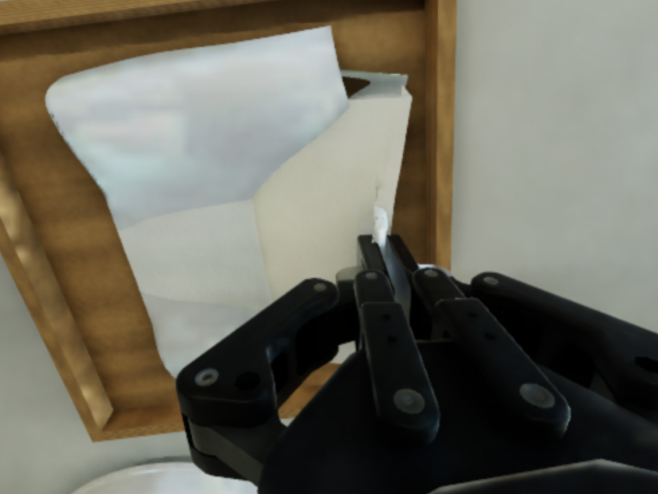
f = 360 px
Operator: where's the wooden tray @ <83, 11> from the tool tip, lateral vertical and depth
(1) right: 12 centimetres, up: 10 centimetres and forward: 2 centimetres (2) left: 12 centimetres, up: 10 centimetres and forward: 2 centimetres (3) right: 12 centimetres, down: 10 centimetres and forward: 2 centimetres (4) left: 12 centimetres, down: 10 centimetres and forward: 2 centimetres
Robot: 2
